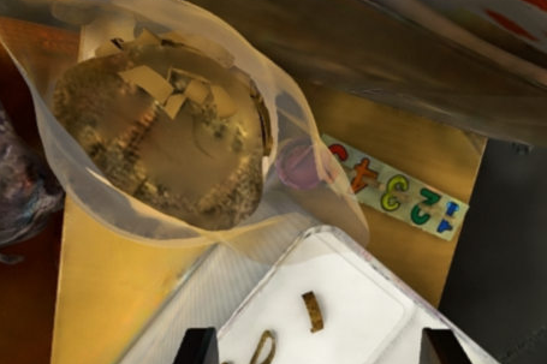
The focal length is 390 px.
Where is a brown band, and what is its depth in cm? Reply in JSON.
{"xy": [269, 359], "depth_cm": 44.0}
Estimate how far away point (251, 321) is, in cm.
43.1
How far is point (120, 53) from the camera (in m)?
0.21
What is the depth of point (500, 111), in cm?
23.9
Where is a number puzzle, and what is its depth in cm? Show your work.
Pixel: (362, 175)
Opposite edges: (375, 208), (395, 168)
Span in the image = √((395 - 375)² + (208 - 168)²) = 45 px
True span ≈ 4.9 cm
Depth = focal length × true span / span in the image = 390 × 4.9 / 45 = 42.5 cm
